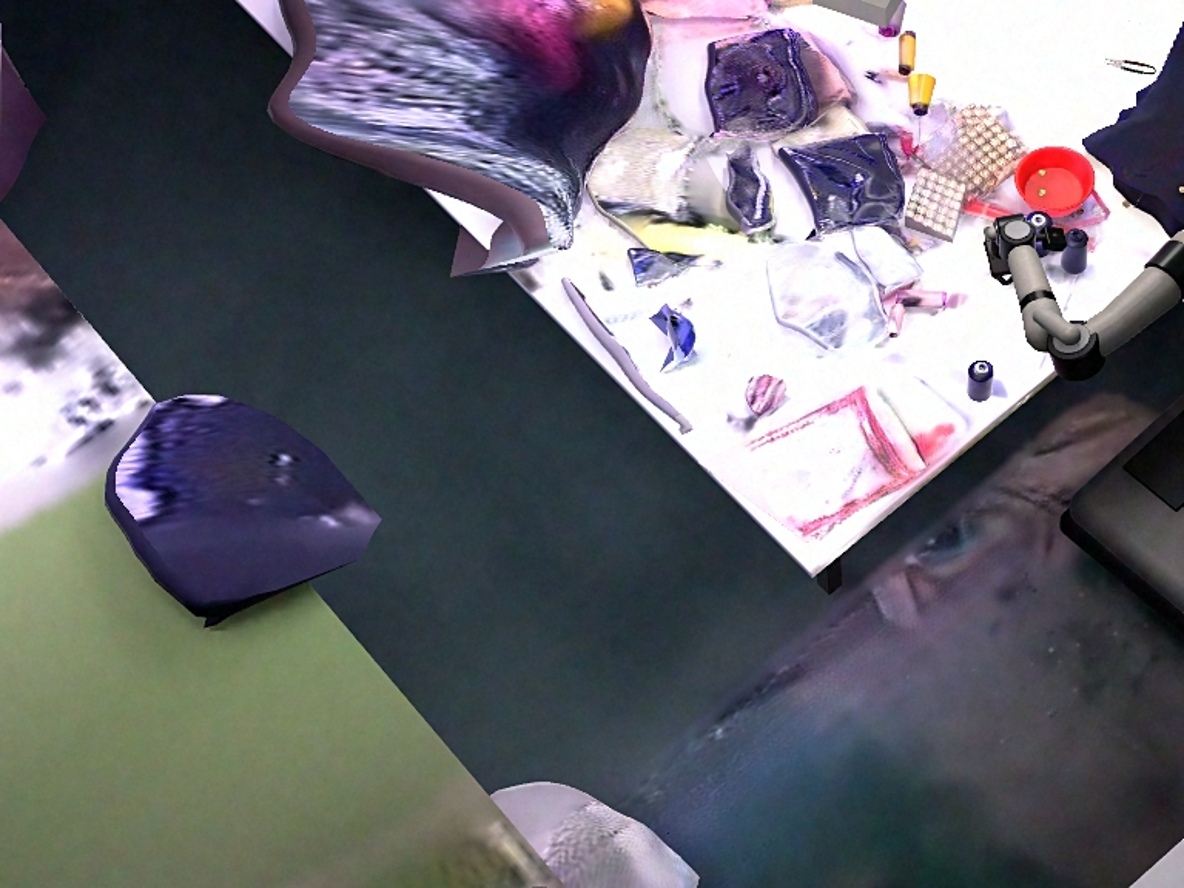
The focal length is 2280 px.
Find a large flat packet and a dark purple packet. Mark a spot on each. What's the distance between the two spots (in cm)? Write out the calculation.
Large flat packet: at (811, 487), depth ≈ 431.1 cm
Dark purple packet: at (748, 97), depth ≈ 472.1 cm
Offset in the image plane ≈ 80.4 cm
Depth offset = 472.1 - 431.1 = 41.0 cm
Straight-line distance = √(offset in the image plane² + depth offset²) = √(80.4² + 41.0²) = 90.3 cm
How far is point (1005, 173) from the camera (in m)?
4.58
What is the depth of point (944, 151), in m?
4.62
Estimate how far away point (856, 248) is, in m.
4.53
